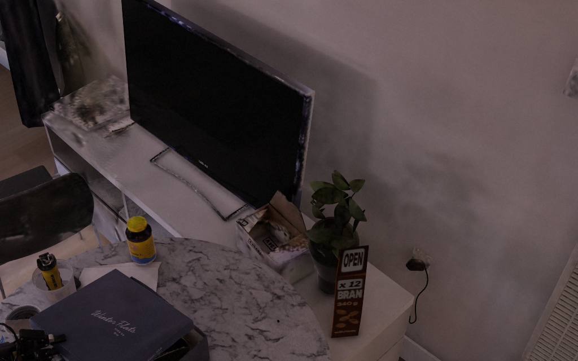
What depth would a depth sensor at the camera report for point x=489, y=10?
=> Somewhere near 1.64 m.
depth from camera for the shoe box lid located at x=106, y=304
=> It's 1.70 m away.
Which object lies further away from the lens, the flat mottled slab located at x=96, y=95 or the potted plant located at x=341, y=232?
=> The flat mottled slab lies farther out.
Give me the depth of the jar located at x=143, y=242.
=> Depth: 1.99 m.
The chair located at x=52, y=211 is how far from the camera?
=> Estimated at 2.34 m.
Looking at this photo, would you say point x=281, y=142 is nearer to the camera than point x=135, y=359?
=> No
From this vantage point, how far off is point x=543, y=210?
=> Point x=543, y=210 sits about 1.84 m away.
Is point x=472, y=105 or is the television located at x=262, y=128 the farther one from the camera?
=> Probably the television located at x=262, y=128.
